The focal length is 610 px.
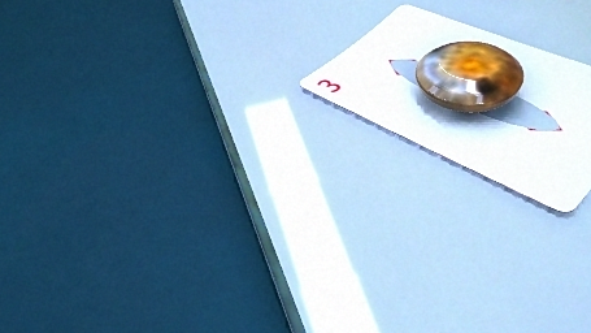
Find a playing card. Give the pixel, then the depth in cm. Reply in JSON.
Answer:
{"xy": [522, 163], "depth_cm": 16.2}

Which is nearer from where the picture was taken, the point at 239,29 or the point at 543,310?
the point at 543,310

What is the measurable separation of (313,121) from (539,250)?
0.235 ft

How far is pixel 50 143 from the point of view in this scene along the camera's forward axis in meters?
0.196

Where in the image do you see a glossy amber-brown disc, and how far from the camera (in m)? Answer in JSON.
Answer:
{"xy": [496, 85], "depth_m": 0.170}

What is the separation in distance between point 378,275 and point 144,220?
0.067m

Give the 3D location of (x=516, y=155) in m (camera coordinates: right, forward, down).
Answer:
(0.058, 0.164, -0.003)

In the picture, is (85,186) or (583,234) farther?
(85,186)

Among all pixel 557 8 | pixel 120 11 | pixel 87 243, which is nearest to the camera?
pixel 87 243

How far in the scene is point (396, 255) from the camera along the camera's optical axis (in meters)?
0.146

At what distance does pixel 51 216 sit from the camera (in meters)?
0.173

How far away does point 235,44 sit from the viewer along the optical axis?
216 mm

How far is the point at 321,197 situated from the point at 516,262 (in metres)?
0.049

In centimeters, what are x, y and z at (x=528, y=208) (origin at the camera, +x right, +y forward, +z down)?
(5.6, 15.2, 1.0)

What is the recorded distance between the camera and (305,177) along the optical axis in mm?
166

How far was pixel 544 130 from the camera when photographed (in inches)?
6.69

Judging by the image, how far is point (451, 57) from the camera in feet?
0.585

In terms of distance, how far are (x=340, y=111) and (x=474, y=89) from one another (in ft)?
0.127

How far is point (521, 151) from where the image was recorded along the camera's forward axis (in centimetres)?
16.5
